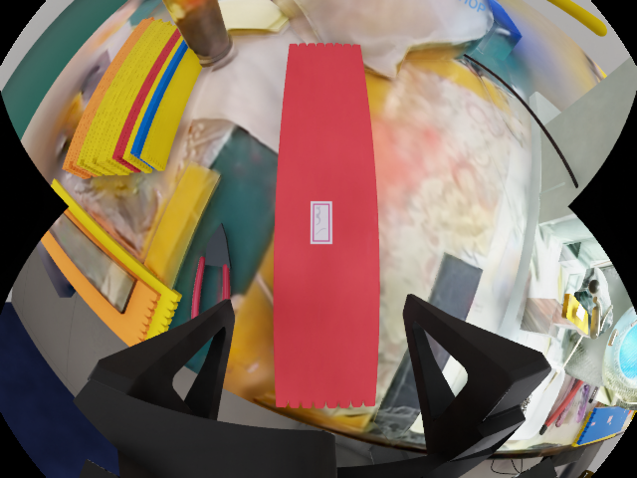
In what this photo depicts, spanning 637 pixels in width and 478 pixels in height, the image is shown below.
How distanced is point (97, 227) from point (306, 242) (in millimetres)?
266

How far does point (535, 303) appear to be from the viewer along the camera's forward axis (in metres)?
0.181

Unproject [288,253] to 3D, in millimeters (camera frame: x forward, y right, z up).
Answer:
(174, -21, -10)

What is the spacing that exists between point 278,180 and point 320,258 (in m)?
0.066

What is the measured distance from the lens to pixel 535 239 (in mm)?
207

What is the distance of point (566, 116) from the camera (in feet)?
0.556

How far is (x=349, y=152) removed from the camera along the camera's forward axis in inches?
7.30

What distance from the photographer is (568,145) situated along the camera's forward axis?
16.7 centimetres

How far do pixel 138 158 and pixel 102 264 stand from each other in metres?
0.123

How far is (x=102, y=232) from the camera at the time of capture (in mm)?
219

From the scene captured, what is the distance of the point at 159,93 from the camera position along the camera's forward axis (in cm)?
20.5

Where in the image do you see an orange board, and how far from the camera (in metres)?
[145, 302], 0.202 metres

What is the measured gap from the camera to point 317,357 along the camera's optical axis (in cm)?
16.3

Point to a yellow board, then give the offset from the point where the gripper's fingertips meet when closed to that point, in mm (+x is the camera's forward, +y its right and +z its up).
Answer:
[163, 309], offset (86, -153, -35)

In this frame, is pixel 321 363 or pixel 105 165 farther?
pixel 105 165

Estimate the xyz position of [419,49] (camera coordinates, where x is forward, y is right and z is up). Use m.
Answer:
(0.240, 0.131, 0.247)

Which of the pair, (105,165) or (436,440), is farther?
(105,165)

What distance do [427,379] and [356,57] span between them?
269mm

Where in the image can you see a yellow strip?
[193,200]

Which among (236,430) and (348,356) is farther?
(348,356)
